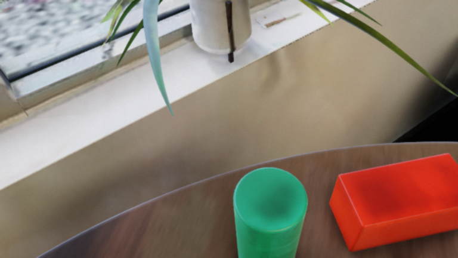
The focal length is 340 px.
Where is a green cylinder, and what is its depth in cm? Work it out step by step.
Location: (274, 212)
Edges: (234, 212), (305, 212)
Span in pixels = 305 - 234 = 71 px
Actual span: about 2.6 cm
Depth = focal length * actual span / span in pixels = 340 * 2.6 / 71 = 12.5 cm
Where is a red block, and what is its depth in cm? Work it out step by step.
Location: (400, 202)
Edges: (389, 164), (404, 240)
Span in pixels = sqrt((404 - 389)^2 + (240 - 164)^2) = 77 px
Actual span: about 3.9 cm
Depth = focal length * actual span / span in pixels = 340 * 3.9 / 77 = 17.2 cm
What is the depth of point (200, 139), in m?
0.65
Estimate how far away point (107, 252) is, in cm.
18.3
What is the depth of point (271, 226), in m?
0.12
